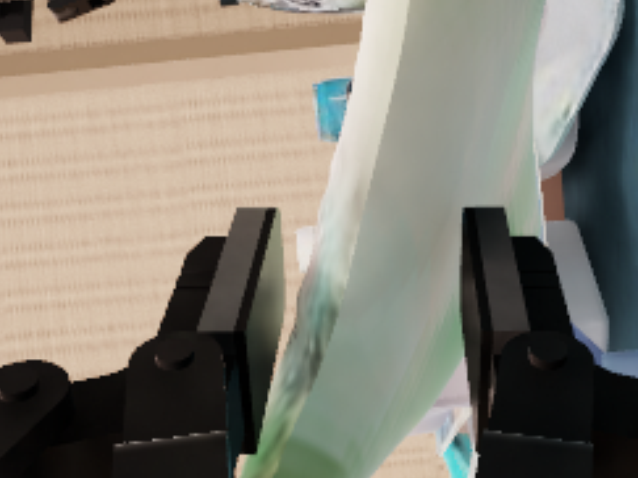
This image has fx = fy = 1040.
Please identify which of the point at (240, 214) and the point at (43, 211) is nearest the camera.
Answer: the point at (240, 214)
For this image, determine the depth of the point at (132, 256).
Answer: 2.01 meters
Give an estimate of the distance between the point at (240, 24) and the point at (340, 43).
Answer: 0.19 meters
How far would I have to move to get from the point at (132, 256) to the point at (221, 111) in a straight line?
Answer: 0.32 meters
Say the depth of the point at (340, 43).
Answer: 2.00 meters
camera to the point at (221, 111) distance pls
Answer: 2.01 meters
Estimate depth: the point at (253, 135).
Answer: 2.01 meters
